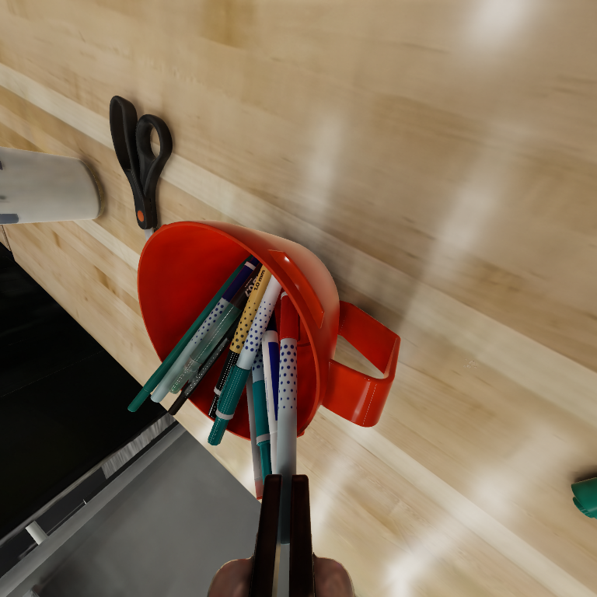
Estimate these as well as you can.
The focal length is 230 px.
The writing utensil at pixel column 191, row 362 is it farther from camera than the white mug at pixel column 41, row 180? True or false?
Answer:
False.
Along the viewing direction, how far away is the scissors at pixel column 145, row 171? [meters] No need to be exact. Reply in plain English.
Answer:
The z-distance from the camera to the scissors at pixel column 145, row 171 is 0.21m.
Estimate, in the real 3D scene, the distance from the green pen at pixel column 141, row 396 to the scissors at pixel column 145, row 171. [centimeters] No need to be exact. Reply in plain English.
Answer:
Going straight from the green pen at pixel column 141, row 396 to the scissors at pixel column 145, row 171 covers 20cm.
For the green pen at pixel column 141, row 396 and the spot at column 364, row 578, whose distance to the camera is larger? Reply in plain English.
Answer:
Depth comparison of the green pen at pixel column 141, row 396 and the spot at column 364, row 578: the farther is the spot at column 364, row 578.
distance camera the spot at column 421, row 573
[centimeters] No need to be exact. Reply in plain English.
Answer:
In camera coordinates, the spot at column 421, row 573 has a depth of 23cm.
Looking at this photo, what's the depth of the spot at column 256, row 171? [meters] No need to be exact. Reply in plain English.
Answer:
The z-distance from the camera to the spot at column 256, row 171 is 0.17m.
